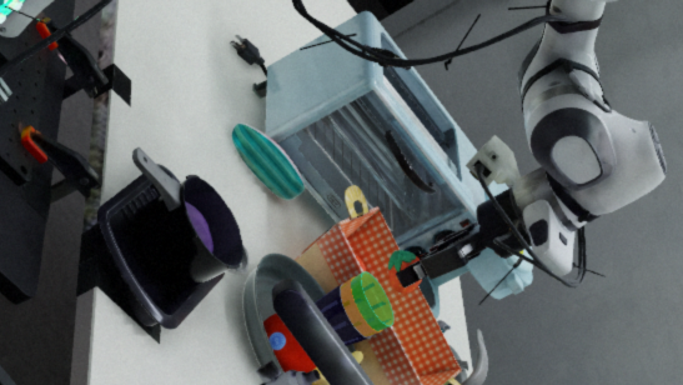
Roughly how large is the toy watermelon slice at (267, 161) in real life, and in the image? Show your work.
True size ≈ 13.0 cm
Edges: (235, 124), (298, 196)
Size in the image = √((298 − 235)² + (196 − 124)²) = 96 px
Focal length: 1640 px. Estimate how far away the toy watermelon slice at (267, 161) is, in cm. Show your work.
Depth = focal length × true size ÷ size in the image = 1640 × 13.0 ÷ 96 = 222.1 cm
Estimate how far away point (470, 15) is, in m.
3.806
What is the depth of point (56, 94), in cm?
194.3
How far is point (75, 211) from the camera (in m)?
3.423
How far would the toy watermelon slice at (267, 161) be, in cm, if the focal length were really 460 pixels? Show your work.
Depth = focal length × true size ÷ size in the image = 460 × 13.0 ÷ 96 = 62.3 cm
